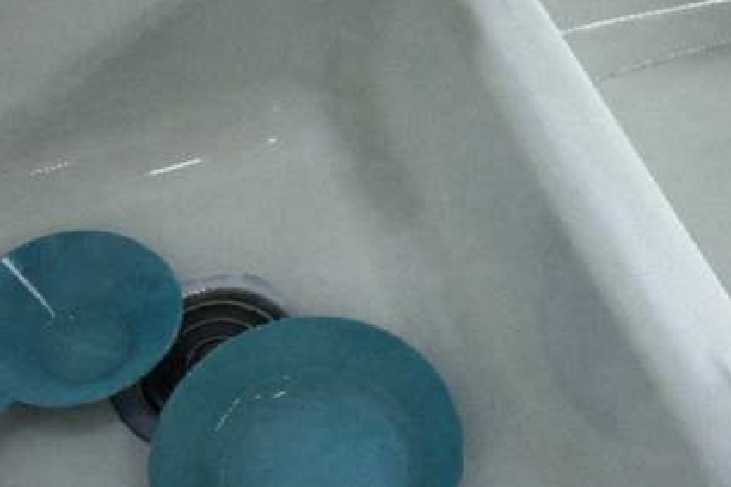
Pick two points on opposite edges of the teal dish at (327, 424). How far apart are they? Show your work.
Actual size ≈ 14.6 cm
Edge pixels: (149, 447), (464, 447)
Size in pixels = 464 - 149 = 315 px
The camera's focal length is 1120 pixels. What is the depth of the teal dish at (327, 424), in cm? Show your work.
Depth = focal length × actual size / size in pixels = 1120 × 14.6 / 315 = 51.9 cm
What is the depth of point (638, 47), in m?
0.732
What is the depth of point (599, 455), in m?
0.482
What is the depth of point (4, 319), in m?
0.556
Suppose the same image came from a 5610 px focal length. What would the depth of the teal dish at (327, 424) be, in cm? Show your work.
Depth = focal length × actual size / size in pixels = 5610 × 14.6 / 315 = 260.0 cm
